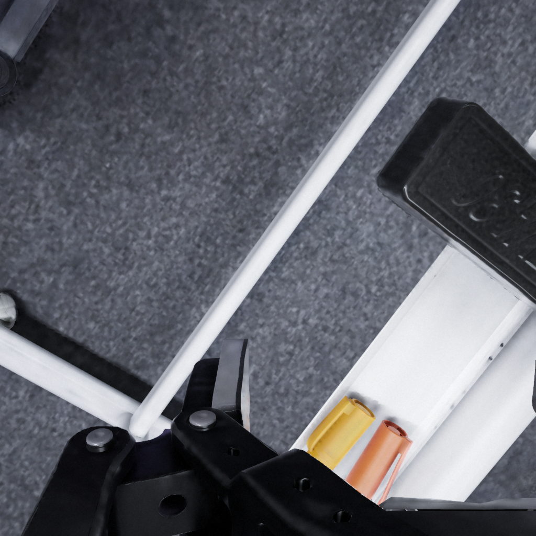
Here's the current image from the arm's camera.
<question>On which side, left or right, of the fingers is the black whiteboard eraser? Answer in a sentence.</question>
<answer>Pretty sure it's right.</answer>
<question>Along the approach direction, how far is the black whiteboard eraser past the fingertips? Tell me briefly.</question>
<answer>Around 0.104 m forward.</answer>
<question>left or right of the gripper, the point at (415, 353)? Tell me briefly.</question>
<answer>My answer: right.</answer>
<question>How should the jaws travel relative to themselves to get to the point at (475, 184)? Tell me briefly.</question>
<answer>Should be 0.055 m right, 0.029 m up and 0.103 m forward.</answer>
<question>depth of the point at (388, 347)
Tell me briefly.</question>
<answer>0.318 m.</answer>
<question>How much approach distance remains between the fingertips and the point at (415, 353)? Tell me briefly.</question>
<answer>Estimated 0.138 m.</answer>
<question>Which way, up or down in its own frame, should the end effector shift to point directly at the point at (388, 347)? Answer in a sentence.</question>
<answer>In gripper coordinates, pointing straight at the point at (388, 347) requires the gripper to move down.</answer>
